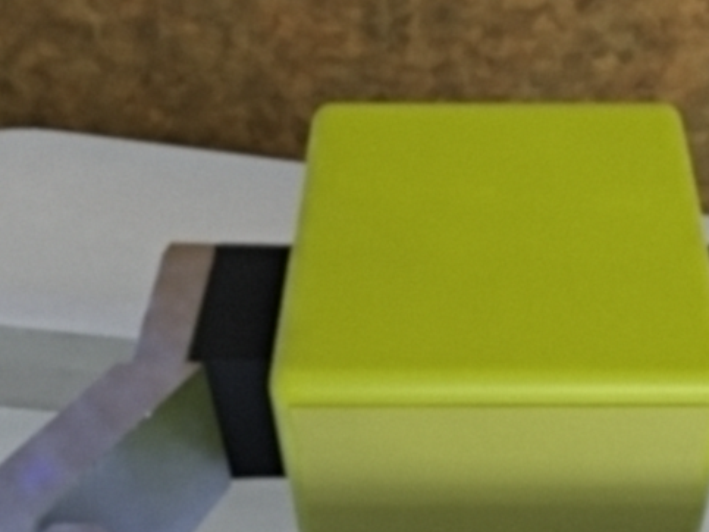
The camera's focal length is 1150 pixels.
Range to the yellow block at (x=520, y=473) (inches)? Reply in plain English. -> The yellow block at (x=520, y=473) has a depth from the camera of 3.6 inches.
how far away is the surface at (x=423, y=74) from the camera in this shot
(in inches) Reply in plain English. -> Relative to the camera, the surface at (x=423, y=74) sits at a depth of 12.0 inches.
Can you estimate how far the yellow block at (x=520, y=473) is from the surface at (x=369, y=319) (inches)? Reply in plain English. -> The straight-line distance between the surface at (x=369, y=319) and the yellow block at (x=520, y=473) is 0.7 inches.
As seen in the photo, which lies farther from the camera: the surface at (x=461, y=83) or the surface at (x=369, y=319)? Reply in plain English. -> Of the surface at (x=461, y=83) and the surface at (x=369, y=319), the one farther from the camera is the surface at (x=461, y=83).
